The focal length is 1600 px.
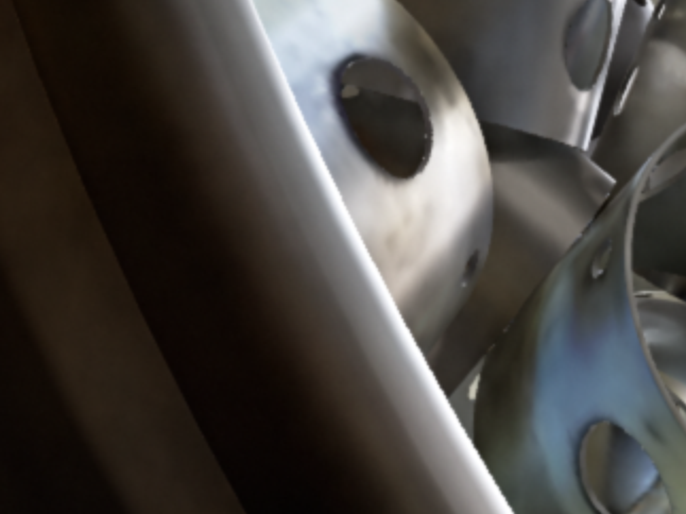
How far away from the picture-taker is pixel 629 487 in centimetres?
42.6

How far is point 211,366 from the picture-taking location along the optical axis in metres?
0.185

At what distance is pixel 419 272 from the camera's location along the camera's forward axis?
0.925ft

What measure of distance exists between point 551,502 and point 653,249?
0.084 meters

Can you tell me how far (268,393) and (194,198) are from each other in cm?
2.4

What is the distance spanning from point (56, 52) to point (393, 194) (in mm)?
94

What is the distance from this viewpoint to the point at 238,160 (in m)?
0.185

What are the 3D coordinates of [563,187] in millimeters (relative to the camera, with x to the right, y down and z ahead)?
(51, -16, 364)

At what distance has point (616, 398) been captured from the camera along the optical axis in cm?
28.8

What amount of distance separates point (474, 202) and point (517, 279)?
52mm

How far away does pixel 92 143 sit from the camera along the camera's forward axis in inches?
7.47

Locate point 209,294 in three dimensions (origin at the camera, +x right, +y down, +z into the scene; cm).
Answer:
(-1.5, 0.4, 18.3)

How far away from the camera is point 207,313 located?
18.4 centimetres

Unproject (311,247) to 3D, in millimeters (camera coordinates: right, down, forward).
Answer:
(-4, -1, 186)

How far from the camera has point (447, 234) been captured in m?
0.291

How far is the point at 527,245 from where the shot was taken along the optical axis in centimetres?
35.2
